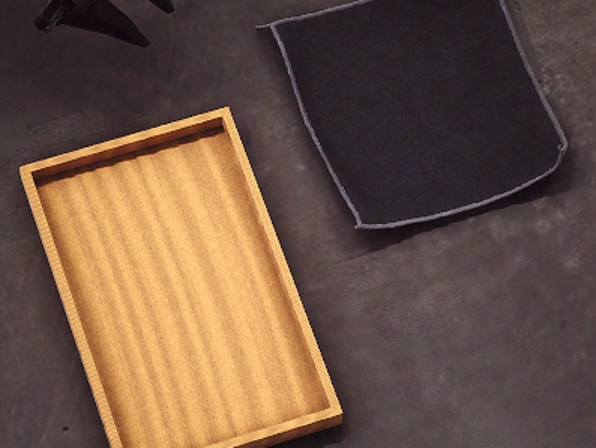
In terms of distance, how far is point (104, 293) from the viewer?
239.1cm

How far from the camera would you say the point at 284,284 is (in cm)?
238.6

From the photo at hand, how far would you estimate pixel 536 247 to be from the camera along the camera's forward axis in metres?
2.431

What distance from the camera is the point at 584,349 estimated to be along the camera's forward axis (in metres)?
2.387

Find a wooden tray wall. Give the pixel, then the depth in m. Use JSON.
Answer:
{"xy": [332, 399], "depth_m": 2.334}

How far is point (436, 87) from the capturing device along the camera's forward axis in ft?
8.183

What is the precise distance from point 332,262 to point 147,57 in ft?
0.892

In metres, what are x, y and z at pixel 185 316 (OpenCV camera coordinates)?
(-0.101, 0.083, 2.384)

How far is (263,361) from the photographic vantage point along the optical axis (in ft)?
7.763

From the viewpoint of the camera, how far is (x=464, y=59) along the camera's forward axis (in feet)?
8.215

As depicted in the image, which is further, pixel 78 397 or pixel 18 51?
pixel 18 51

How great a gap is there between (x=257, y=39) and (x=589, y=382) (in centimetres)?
45.7

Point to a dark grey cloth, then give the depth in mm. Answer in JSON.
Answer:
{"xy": [415, 131], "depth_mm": 2476}

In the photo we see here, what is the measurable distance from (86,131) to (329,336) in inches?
11.95

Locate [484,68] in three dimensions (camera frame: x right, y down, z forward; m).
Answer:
(0.175, -0.146, 2.503)

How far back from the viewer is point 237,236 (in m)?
2.419

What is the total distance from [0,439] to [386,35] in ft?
1.757
